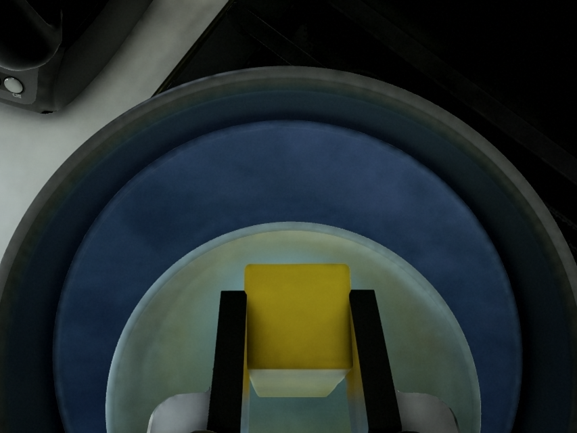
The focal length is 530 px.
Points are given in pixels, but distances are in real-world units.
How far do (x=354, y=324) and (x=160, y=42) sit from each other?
23.6cm

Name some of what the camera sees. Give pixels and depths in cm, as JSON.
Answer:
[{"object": "yellow block", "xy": [318, 355], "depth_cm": 12.6}]

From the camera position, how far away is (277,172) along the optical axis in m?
0.240

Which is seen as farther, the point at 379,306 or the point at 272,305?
the point at 379,306

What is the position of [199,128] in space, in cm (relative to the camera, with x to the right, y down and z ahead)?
(-3.3, -3.2, 19.5)

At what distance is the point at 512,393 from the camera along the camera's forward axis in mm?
193

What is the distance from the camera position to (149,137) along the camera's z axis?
0.181 m

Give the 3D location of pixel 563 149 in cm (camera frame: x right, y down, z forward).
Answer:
(13.6, -3.3, 26.8)

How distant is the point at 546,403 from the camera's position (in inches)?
7.13

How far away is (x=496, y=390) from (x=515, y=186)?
0.273ft

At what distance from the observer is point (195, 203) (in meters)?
0.240

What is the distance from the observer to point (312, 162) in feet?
0.756

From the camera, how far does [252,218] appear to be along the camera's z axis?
0.838 feet

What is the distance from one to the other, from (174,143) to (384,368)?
0.392 ft

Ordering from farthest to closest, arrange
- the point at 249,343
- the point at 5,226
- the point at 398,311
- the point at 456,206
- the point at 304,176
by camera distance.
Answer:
the point at 5,226 → the point at 304,176 → the point at 456,206 → the point at 398,311 → the point at 249,343

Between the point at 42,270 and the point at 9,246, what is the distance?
0.017 m

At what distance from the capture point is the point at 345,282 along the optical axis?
0.438ft

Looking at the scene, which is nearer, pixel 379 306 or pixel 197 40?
pixel 379 306
